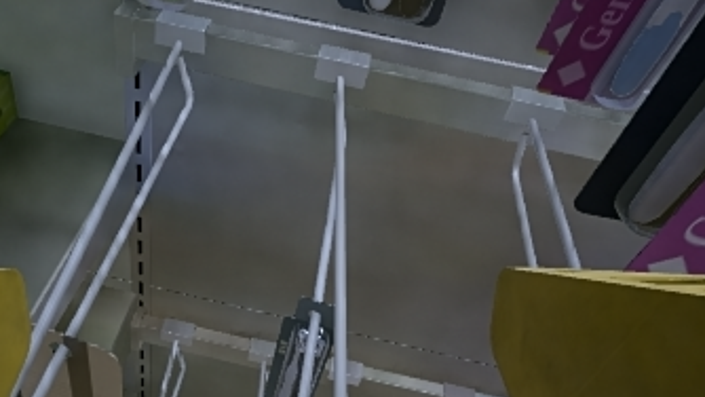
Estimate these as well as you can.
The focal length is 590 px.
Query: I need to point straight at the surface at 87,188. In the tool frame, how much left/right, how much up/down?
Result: 13.0 centimetres to the left, 7.8 centimetres down
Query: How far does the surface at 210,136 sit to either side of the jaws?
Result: 4.6 centimetres to the left
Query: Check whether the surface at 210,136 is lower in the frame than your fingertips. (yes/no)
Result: no
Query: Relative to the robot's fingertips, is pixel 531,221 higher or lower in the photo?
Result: higher
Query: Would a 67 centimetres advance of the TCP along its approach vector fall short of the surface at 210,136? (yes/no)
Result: no
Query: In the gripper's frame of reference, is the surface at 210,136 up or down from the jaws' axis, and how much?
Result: 4.9 centimetres down
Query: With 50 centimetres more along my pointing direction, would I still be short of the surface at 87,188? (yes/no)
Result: no
